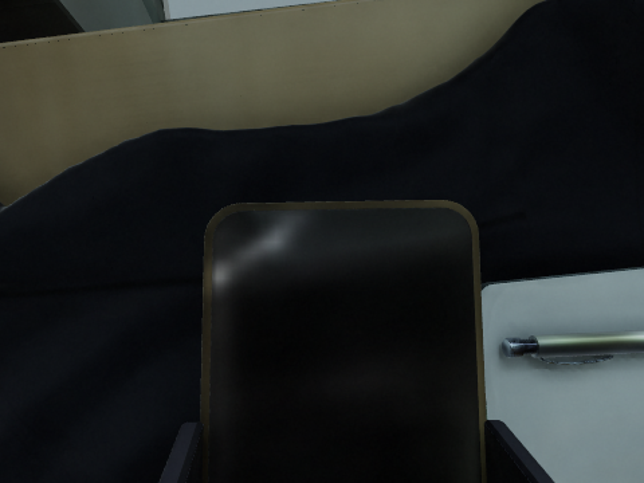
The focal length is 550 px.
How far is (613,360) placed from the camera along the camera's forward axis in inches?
9.92

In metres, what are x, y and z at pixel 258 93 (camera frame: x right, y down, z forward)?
(-0.029, -0.067, 0.246)

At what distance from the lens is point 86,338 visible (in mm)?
214

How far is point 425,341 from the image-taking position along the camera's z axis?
151 millimetres

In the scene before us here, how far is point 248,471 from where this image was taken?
143 mm

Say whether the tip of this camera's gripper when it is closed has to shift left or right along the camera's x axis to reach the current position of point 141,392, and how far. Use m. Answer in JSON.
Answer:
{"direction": "left", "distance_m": 0.079}

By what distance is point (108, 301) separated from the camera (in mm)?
215

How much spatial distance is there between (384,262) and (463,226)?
0.080ft

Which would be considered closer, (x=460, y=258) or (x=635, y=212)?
(x=460, y=258)

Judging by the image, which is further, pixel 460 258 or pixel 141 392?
pixel 141 392

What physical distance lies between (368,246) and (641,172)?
0.555ft

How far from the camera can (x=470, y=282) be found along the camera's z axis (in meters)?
0.154

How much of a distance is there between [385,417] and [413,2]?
19.1cm

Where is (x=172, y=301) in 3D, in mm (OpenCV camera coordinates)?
(-61, 24, 219)

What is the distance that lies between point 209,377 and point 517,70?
0.179 m

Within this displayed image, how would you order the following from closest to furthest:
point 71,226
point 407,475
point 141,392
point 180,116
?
point 407,475, point 71,226, point 141,392, point 180,116

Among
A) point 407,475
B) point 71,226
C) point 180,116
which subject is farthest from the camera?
point 180,116

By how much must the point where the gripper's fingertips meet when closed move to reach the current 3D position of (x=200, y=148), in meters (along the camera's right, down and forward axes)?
(-0.050, -0.092, 0.040)

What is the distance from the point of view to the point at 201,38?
242 millimetres

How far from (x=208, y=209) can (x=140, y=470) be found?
10.9cm

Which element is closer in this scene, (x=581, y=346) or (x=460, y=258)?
(x=460, y=258)

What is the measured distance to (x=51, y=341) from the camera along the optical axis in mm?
214

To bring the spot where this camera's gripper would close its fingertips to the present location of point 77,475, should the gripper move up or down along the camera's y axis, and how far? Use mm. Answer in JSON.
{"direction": "down", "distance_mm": 37}

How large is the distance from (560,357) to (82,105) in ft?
0.775

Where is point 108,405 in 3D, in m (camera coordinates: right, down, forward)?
(-0.088, 0.067, 0.220)

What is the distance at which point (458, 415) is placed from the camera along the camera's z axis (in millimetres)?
149

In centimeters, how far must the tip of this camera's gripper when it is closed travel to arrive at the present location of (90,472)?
11.7
